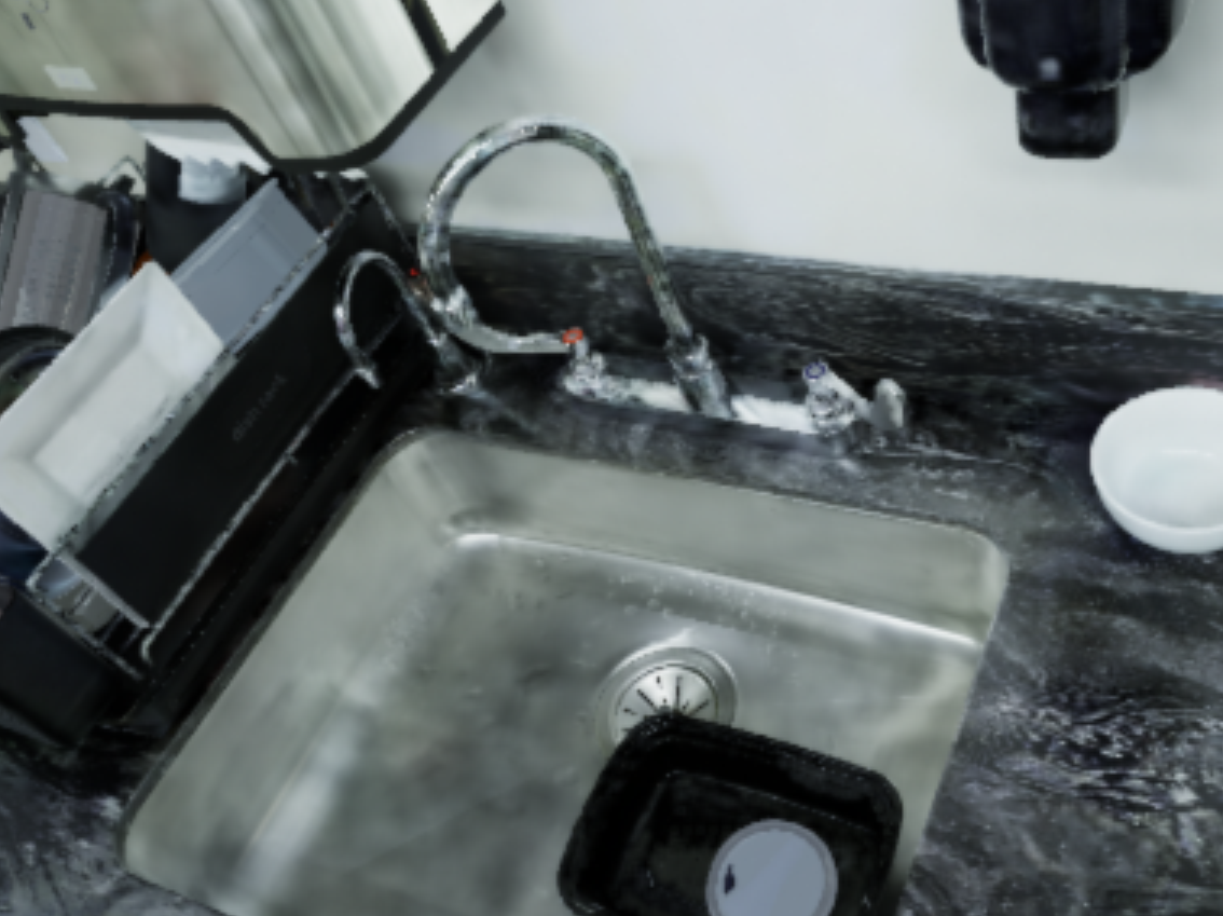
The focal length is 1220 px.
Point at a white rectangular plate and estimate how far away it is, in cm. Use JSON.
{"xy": [153, 328], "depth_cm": 81.8}
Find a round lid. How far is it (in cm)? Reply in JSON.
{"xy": [752, 875], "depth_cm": 83.8}
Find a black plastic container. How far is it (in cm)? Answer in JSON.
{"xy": [645, 839], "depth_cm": 88.4}
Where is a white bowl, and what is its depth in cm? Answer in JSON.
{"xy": [1146, 458], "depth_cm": 80.9}
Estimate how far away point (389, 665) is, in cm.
102.9
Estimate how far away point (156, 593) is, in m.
0.830
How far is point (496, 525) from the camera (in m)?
1.092
